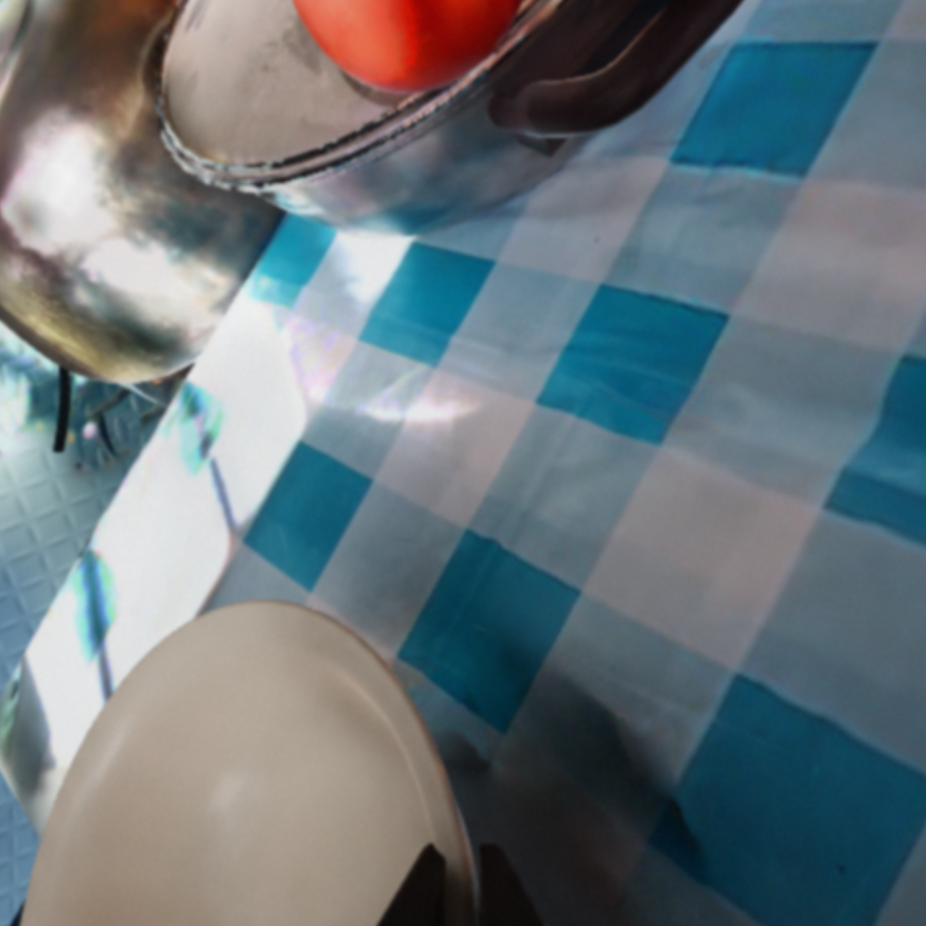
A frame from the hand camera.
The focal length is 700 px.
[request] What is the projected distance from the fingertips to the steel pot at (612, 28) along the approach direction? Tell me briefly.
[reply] 6.3 inches more.
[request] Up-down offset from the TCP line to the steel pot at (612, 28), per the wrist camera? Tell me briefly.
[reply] Just 6.5 inches up.
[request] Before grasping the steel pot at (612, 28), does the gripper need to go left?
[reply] No.
